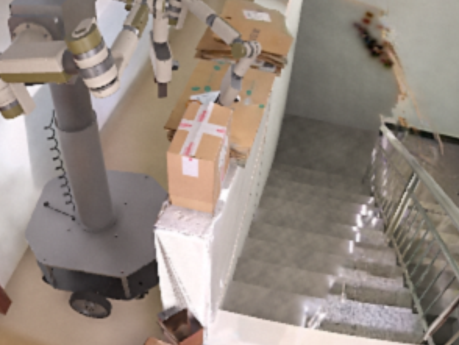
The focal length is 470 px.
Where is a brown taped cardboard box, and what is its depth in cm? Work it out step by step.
Position in the image: (188, 175)
Endpoints: (187, 207), (210, 101)
Size in pixels = √((210 − 187)² + (207 − 101)²) = 108 px
Real size ≈ 34.5 cm
Distance = focal length × real size / size in pixels = 470 × 34.5 / 108 = 150.1 cm
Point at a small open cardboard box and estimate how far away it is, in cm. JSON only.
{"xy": [186, 334], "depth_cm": 187.8}
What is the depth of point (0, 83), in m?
1.030
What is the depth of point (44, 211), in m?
2.015
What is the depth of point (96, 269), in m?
1.820
